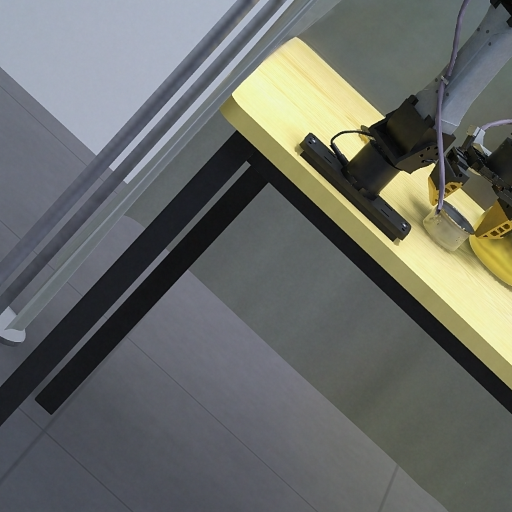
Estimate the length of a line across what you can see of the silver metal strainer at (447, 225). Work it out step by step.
Actual size ≈ 6.5 cm
Endpoints: (432, 210), (463, 241)
Size in the image = √((463 − 432)² + (241 − 210)²) = 44 px
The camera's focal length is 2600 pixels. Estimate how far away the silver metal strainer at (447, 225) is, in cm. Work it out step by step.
Depth = focal length × actual size ÷ size in the image = 2600 × 6.5 ÷ 44 = 384.1 cm
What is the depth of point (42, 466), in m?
4.157
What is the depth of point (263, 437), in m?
4.958
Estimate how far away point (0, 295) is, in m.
4.560
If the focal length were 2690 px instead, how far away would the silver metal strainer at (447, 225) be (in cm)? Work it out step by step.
Depth = focal length × actual size ÷ size in the image = 2690 × 6.5 ÷ 44 = 397.4 cm
